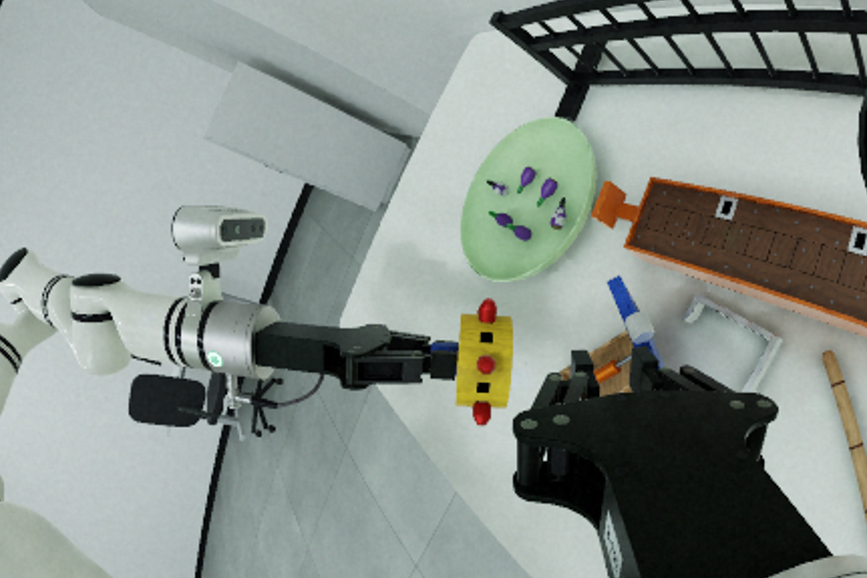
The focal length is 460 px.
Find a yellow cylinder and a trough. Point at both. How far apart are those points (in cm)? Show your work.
Yellow cylinder: pixel (469, 385), depth ≈ 29.7 cm
Trough: pixel (823, 274), depth ≈ 23.9 cm
Difference in the image plane ≈ 23.7 cm
Depth difference = 29.7 − 23.9 = 5.8 cm
Distance = √(difference in the image plane² + depth difference²) = √(23.7² + 5.8²) = 24.4 cm
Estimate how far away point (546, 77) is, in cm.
57.3
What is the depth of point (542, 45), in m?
0.435
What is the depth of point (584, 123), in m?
0.494
